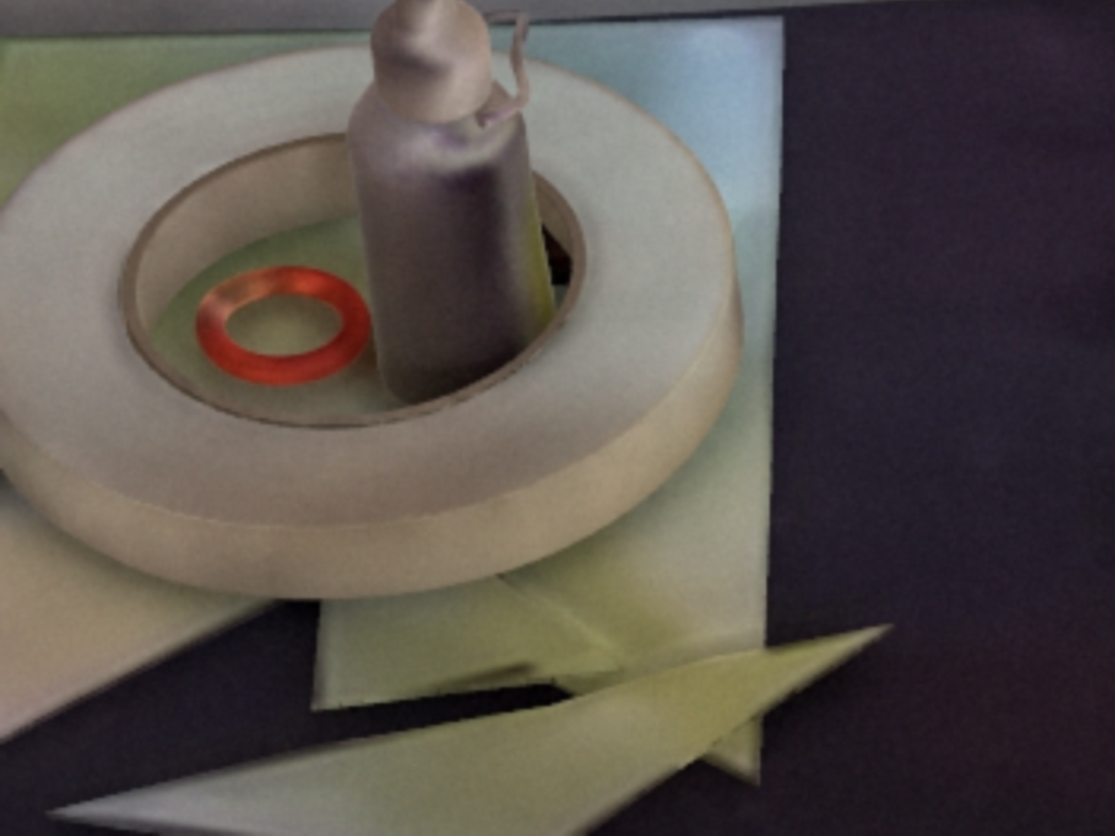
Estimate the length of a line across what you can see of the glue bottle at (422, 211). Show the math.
Real size ≈ 3.2 cm
Endpoints: (358, 218), (534, 200)
Size in the image = sqrt((534 - 358)^2 + (218 - 200)^2) = 177 px
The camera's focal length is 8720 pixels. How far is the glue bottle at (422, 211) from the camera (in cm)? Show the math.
Distance = focal length * real size / size in the image = 8720 * 3.2 / 177 = 157.6 cm
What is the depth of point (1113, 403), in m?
1.582
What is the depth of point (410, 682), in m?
1.521
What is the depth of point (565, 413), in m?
1.550
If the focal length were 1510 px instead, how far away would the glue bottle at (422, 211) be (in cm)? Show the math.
Distance = focal length * real size / size in the image = 1510 * 3.2 / 177 = 27.3 cm
